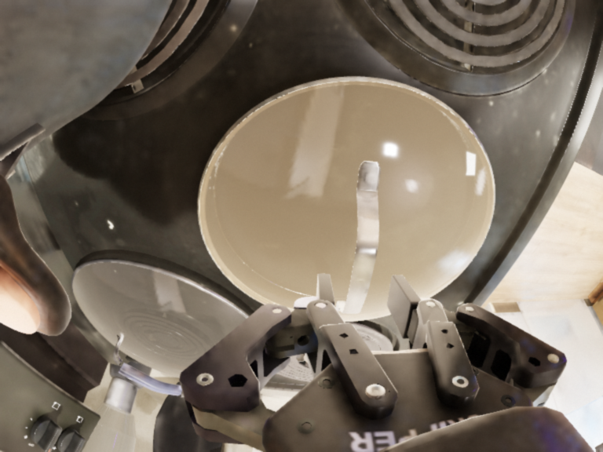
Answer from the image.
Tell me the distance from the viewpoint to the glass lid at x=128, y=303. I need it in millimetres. approximately 274 millimetres
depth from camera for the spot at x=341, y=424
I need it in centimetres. approximately 6.1 centimetres
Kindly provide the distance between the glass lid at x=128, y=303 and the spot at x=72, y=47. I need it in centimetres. approximately 27.9 centimetres
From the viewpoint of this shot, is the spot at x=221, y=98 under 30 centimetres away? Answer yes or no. yes
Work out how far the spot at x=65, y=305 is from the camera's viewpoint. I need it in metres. approximately 0.070 metres
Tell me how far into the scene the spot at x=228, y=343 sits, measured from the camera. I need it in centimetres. approximately 9.1 centimetres
